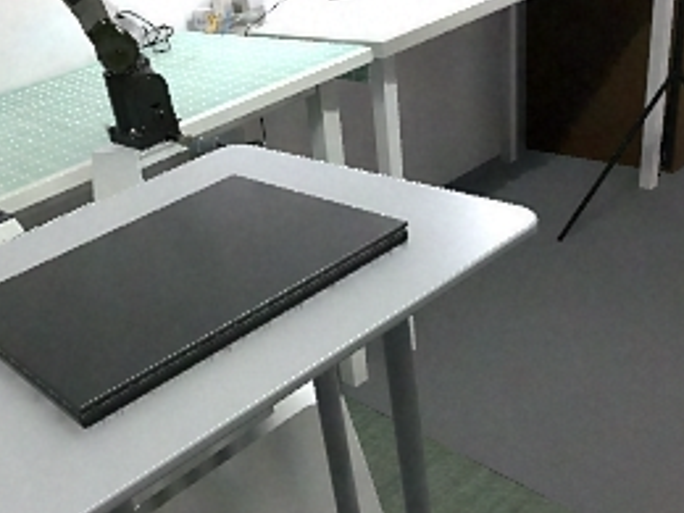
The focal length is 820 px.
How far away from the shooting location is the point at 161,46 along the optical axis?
185.5 cm

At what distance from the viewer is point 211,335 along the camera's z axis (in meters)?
0.567

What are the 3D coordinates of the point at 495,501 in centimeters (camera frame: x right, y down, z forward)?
(26.9, 45.2, 154.1)

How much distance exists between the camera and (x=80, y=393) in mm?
515

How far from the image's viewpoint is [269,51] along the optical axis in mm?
1652

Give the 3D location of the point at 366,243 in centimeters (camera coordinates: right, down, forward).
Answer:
(1.5, -0.9, 66.5)

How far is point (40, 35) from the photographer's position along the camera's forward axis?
170.8 cm

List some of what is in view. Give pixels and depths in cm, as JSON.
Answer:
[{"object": "laptop", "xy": [77, 327], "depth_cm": 59.2}]

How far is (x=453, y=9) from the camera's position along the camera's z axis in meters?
1.747

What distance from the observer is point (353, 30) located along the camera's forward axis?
1.714m

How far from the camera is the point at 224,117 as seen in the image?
1362mm
